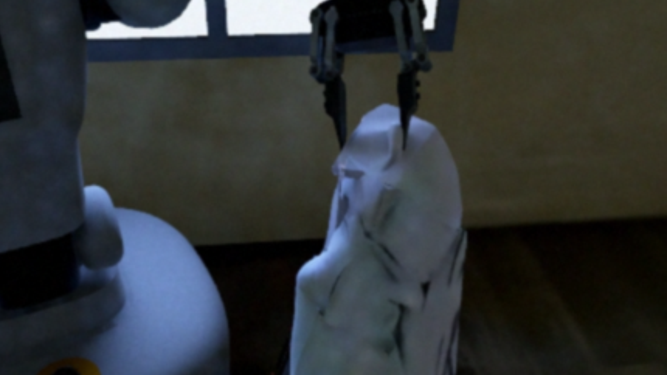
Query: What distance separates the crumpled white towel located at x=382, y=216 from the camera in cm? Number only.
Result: 50
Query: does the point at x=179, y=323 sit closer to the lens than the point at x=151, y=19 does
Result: no
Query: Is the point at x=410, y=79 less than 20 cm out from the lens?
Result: no
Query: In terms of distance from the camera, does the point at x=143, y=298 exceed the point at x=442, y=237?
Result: yes
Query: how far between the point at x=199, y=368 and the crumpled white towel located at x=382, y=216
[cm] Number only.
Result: 61
